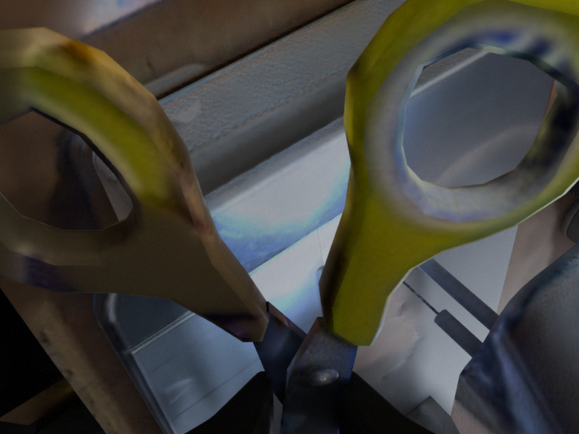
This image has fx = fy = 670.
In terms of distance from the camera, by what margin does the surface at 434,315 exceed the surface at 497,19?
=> 261 millimetres
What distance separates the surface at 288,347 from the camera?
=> 119 millimetres
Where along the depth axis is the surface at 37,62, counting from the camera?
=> 67 millimetres
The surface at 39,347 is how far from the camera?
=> 808 millimetres
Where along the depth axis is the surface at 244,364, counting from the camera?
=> 239 millimetres
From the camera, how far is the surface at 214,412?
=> 247 millimetres
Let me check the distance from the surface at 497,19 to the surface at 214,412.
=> 210 millimetres
